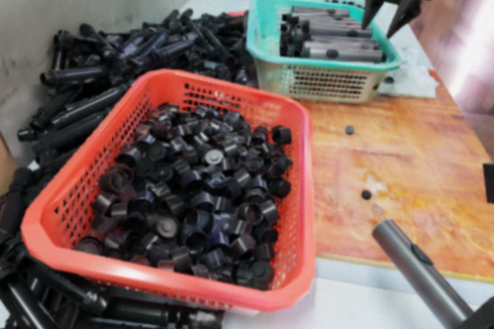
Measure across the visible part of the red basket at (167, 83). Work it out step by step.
Real span ~ 25.6 cm
Edges: (67, 161), (313, 214)
Span in the image = sqrt((313 - 67)**2 + (214 - 161)**2) = 252 px
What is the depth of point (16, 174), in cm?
45.3
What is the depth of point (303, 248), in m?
0.340
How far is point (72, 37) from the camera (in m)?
0.551
